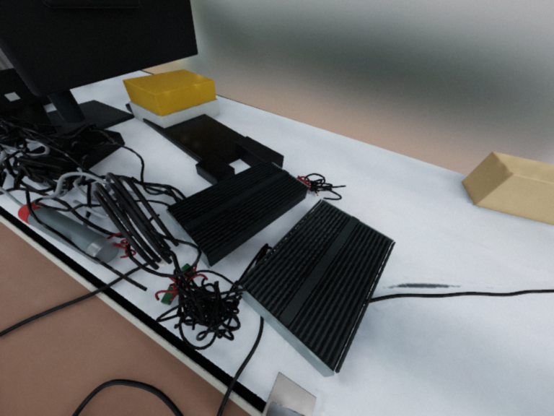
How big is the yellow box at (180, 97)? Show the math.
Physical size: about 24.7 cm
Edges: (130, 106), (215, 91)
Apparent size = sqrt((215 - 130)^2 + (106 - 91)^2) = 86 px
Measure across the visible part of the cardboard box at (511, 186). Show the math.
Physical size: about 13.4 cm
Edges: (505, 213), (519, 157)
Apparent size = sqrt((519 - 505)^2 + (213 - 157)^2) = 58 px
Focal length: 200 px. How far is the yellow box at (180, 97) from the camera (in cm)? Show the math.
Distance = focal length * physical size / apparent size = 200 * 24.7 / 86 = 57.4 cm
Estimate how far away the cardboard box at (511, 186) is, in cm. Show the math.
Distance = focal length * physical size / apparent size = 200 * 13.4 / 58 = 46.2 cm
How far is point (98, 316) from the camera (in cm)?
25.5
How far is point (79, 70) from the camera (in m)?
0.477
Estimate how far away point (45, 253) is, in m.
0.303
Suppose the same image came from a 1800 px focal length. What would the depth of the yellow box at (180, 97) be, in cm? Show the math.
Distance = focal length * physical size / apparent size = 1800 * 24.7 / 86 = 517.0 cm
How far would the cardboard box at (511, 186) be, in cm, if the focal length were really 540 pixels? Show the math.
Distance = focal length * physical size / apparent size = 540 * 13.4 / 58 = 124.8 cm
